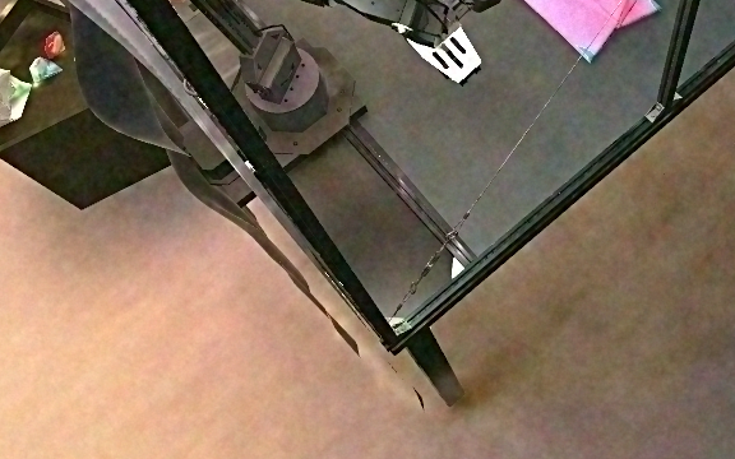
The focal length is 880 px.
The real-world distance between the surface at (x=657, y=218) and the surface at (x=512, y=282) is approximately 1.3 feet.
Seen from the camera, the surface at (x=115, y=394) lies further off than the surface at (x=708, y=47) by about 2.7 feet.
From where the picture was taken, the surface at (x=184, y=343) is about 7.5 feet away.
